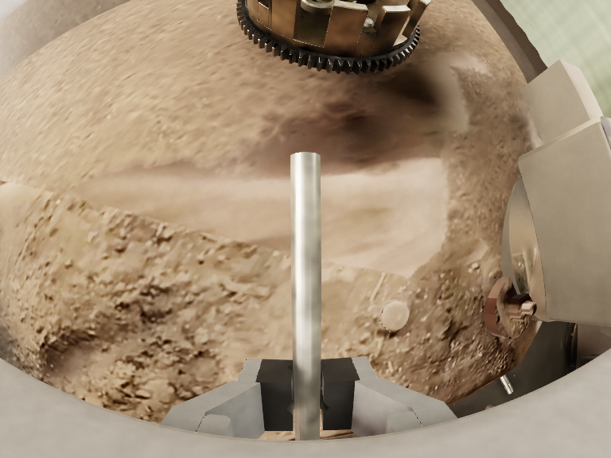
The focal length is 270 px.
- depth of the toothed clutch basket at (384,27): 100 mm
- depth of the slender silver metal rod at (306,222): 74 mm
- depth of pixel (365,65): 124 mm
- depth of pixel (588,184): 111 mm
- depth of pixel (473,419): 31 mm
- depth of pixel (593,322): 111 mm
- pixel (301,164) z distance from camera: 75 mm
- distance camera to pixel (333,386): 63 mm
